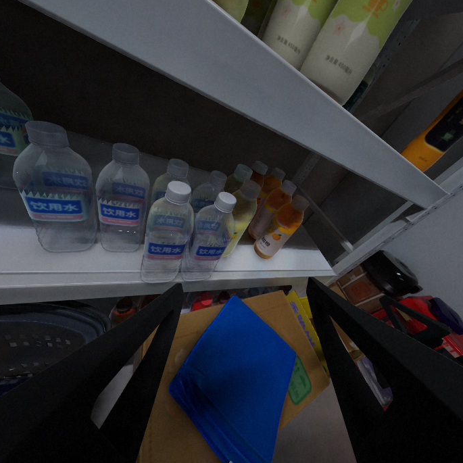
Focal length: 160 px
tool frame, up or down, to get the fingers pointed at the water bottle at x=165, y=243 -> You'd move down.
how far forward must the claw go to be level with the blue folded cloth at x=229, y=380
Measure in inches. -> About 2.1 inches, forward only.
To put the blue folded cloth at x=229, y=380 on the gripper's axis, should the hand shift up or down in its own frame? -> Shift down.
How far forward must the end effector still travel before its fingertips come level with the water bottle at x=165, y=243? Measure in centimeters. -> Roughly 11.8 centimeters.
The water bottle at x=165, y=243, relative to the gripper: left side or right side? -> Looks like left.
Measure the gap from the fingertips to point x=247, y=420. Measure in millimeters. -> About 270 millimeters from point x=247, y=420.
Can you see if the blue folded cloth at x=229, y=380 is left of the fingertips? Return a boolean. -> True
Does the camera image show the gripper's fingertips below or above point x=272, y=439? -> The gripper's fingertips appear above point x=272, y=439 in the camera image.
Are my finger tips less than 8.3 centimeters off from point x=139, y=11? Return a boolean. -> False
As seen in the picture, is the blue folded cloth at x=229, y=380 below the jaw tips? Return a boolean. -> True.
